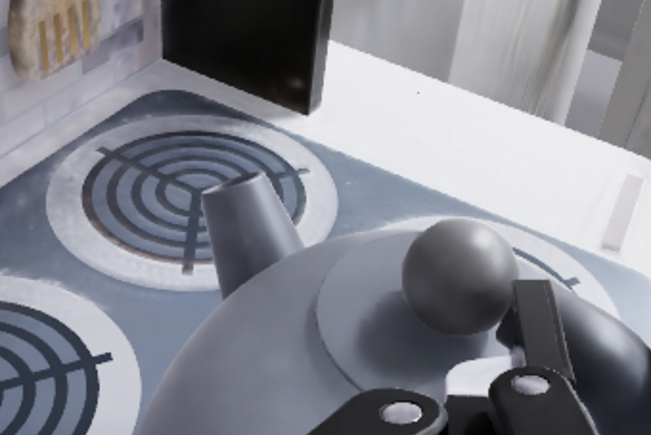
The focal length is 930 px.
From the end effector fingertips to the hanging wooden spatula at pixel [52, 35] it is 28.7 cm.
